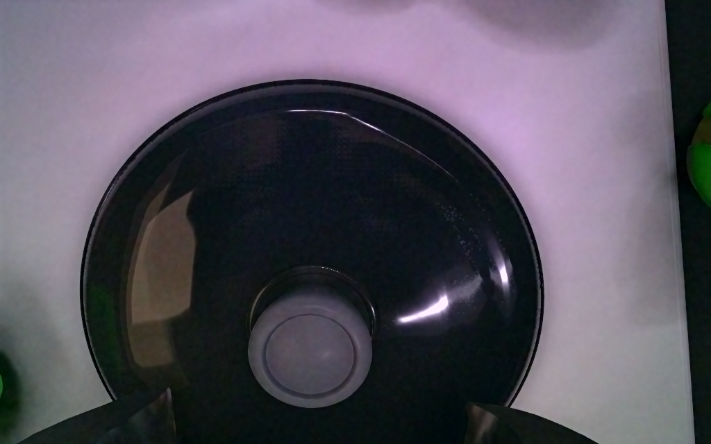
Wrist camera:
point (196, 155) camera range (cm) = 12.2
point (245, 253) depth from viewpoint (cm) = 12.7
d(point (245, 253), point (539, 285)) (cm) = 7.2
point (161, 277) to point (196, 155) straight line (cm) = 3.1
